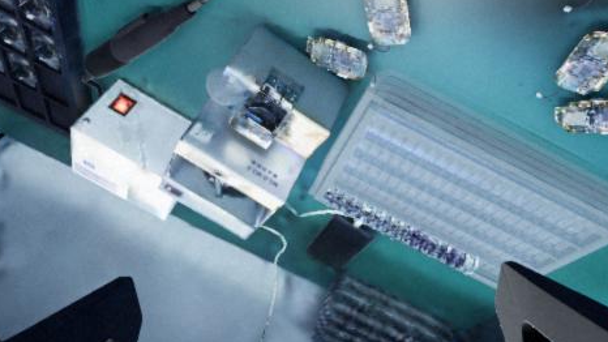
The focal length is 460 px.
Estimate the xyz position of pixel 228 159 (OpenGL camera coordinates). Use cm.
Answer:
(-7.6, 1.2, -47.5)

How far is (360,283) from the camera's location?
2.872 ft

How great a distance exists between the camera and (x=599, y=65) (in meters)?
0.38

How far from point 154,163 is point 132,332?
0.54 m

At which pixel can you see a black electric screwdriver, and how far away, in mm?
(132,47), 559 mm

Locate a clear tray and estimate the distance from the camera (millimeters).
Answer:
(459, 195), 525 millimeters

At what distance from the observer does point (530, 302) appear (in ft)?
0.31

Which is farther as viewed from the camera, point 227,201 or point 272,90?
point 227,201

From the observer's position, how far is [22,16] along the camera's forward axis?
1.988ft

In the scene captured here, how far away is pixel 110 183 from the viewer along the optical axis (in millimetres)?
693

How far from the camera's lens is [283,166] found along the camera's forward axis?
0.50 meters

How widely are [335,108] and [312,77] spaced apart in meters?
0.04

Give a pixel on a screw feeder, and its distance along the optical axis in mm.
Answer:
[281,107], 465 mm

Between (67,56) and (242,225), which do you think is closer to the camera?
(242,225)

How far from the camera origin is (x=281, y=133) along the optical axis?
0.50m

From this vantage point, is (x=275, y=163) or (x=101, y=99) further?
(x=101, y=99)

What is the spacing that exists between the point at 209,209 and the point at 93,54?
0.25 meters

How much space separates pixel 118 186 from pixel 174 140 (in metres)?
0.12

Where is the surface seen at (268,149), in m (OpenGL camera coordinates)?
(-0.038, 0.023, -0.500)

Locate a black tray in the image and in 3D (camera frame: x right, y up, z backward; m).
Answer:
(51, 107), at (-0.407, 0.103, -0.766)

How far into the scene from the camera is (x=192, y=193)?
0.54 meters
